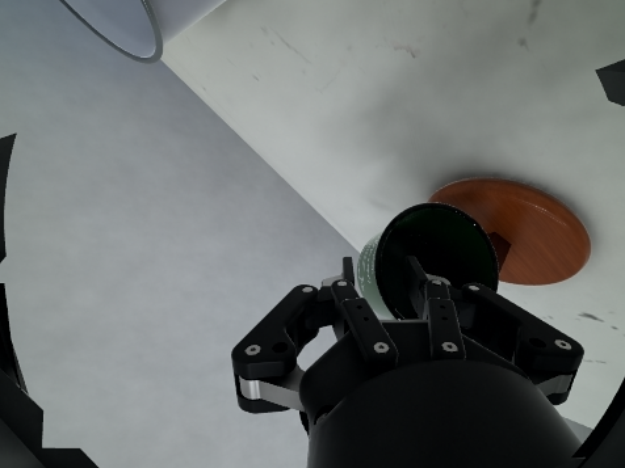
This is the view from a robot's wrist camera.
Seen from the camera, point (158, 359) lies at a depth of 21.7 in.
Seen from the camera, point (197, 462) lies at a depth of 22.4 in.
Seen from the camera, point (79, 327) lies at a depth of 20.0 in.
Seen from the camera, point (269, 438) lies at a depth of 24.7 in.
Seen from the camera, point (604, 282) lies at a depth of 9.5 in.
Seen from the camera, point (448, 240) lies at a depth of 9.8 in.
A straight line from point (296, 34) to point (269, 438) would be 27.6 in long.
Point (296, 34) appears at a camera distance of 9.8 in.
